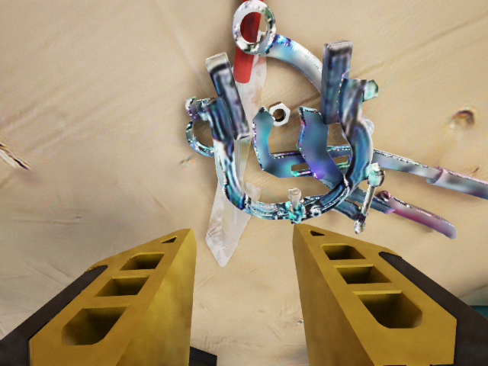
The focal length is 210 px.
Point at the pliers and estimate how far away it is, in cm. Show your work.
Pixel: (322, 171)
Edges: (293, 176), (309, 107)
Span in the image = sqrt((309 - 293)^2 + (176 - 107)^2) = 71 px
Real span ≈ 5.1 cm
Distance from the camera = focal length * real span / span in the image = 210 * 5.1 / 71 = 15.1 cm
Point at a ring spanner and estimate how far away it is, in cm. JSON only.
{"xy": [277, 46], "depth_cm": 11.8}
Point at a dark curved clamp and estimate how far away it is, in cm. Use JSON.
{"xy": [342, 107], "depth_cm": 12.2}
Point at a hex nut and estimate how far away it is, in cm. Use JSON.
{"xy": [284, 118], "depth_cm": 14.7}
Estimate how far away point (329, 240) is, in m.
0.075
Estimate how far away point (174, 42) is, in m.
0.126
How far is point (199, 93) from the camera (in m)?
0.141
